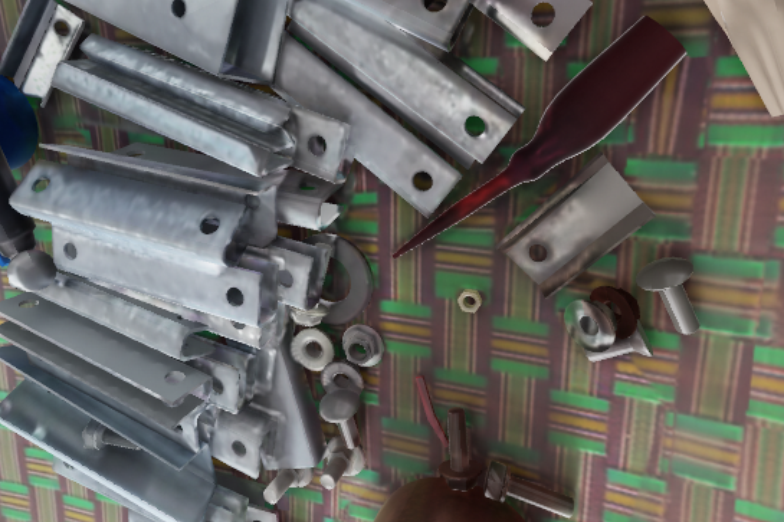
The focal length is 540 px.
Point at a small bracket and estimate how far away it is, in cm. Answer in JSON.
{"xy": [557, 225], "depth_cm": 26.9}
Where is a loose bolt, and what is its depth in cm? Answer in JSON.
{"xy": [458, 468], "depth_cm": 30.2}
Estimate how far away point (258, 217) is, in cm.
28.6
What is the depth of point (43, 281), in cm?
31.5
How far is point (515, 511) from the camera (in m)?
0.306
